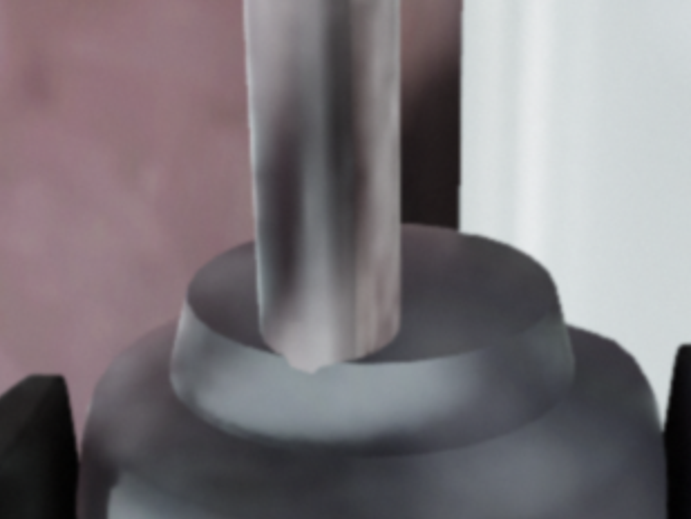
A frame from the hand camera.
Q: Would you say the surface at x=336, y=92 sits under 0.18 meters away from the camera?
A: Yep.
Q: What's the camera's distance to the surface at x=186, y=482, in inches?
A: 4.1 inches.
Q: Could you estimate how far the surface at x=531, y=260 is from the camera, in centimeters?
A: 12.1 centimeters.
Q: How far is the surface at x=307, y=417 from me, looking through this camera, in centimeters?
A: 10.4 centimeters.
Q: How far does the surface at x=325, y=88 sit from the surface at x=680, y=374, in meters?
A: 0.036 meters.
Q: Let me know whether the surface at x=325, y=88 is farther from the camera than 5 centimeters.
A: Yep.
